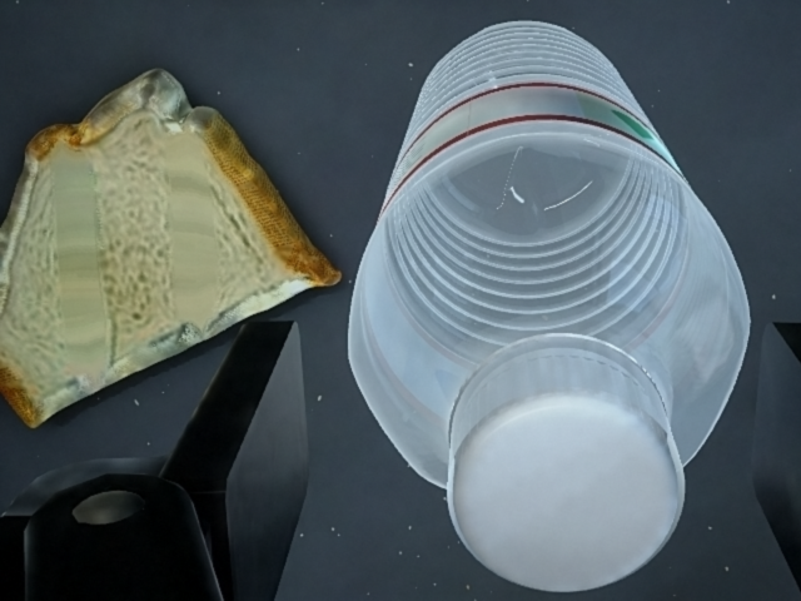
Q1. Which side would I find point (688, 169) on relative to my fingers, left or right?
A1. Right

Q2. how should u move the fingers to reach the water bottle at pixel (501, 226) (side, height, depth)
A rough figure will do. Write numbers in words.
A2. Zero centimetres left / one centimetre up / two centimetres forward

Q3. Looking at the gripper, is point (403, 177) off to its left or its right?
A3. Left

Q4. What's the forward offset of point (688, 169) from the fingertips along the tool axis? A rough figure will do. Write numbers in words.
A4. Eighteen centimetres

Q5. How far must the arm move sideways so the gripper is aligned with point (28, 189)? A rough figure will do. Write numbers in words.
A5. Thirteen centimetres left

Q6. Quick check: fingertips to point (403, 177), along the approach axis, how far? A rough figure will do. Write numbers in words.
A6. Six centimetres

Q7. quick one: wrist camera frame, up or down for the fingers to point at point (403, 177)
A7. Up

